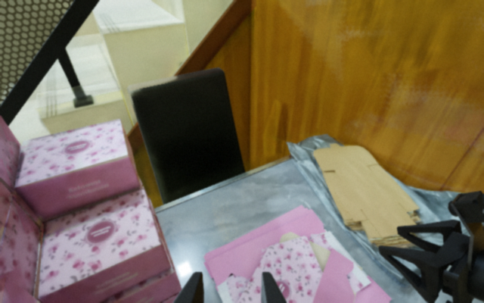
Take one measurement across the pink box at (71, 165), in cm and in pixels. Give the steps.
Actual size ~ 13.2 cm
Opposite edges: (60, 132), (86, 206)
Size in pixels = sqrt((86 - 60)**2 + (206 - 132)**2) = 78 px
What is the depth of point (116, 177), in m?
0.392
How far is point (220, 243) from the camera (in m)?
0.576
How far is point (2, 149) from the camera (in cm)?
33.8
